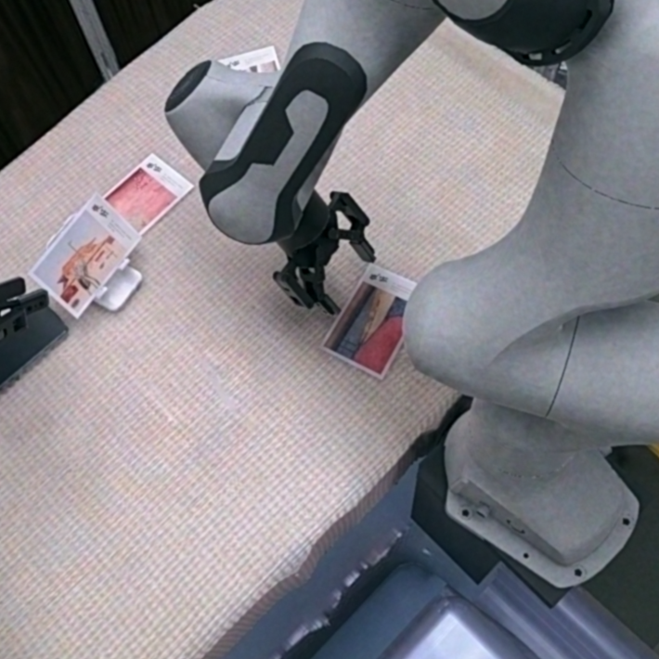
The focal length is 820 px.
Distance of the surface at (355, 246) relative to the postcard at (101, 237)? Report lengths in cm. 32.9 cm
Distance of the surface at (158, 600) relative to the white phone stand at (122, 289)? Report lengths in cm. 40.6 cm
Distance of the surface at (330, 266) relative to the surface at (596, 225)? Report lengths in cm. 61.8 cm
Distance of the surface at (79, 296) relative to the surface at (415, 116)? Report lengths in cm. 53.8 cm
